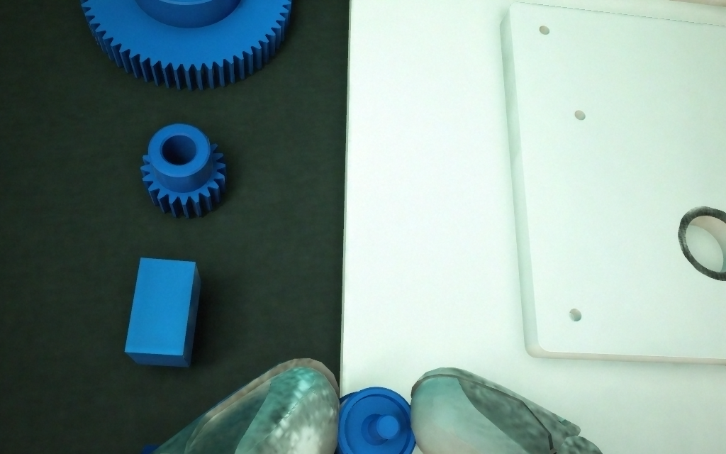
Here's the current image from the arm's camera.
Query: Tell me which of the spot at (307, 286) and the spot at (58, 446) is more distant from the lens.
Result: the spot at (307, 286)
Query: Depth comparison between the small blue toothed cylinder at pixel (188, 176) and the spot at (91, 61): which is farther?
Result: the spot at (91, 61)
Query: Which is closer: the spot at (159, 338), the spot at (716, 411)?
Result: the spot at (159, 338)
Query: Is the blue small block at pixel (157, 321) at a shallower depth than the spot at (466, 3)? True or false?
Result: true
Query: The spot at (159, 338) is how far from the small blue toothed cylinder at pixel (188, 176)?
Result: 1.7 inches
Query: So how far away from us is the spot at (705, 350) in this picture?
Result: 6.7 inches
